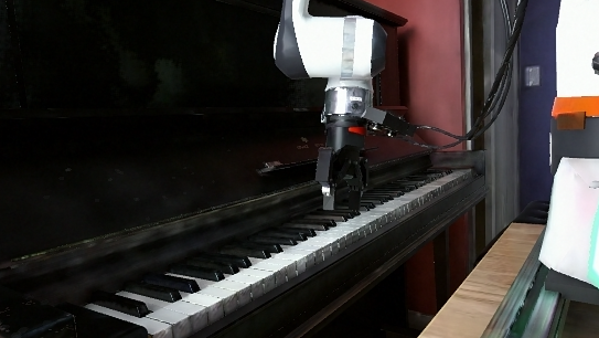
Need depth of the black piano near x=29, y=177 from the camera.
0.507 m.
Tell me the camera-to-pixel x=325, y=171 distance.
0.702 m.
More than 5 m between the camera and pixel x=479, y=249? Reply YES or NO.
NO.
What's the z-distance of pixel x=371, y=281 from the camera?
0.706 m.
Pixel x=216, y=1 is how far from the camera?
0.863 m.
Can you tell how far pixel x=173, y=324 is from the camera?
0.411 m.
